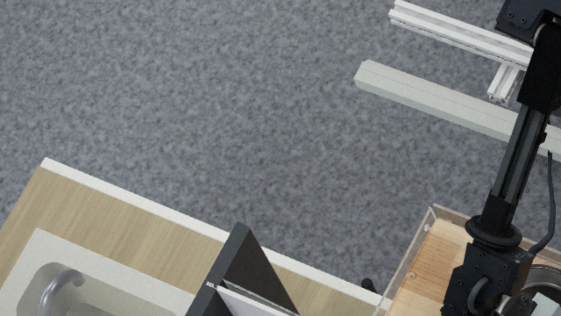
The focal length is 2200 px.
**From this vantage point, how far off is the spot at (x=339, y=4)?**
2.95 metres

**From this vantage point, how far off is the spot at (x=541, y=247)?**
1.86 metres

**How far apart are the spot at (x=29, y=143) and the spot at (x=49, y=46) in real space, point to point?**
0.15 metres

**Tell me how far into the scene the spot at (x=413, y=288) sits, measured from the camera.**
2.09 metres

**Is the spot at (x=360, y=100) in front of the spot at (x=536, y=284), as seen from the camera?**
Nope

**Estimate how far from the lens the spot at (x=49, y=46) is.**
3.03 metres

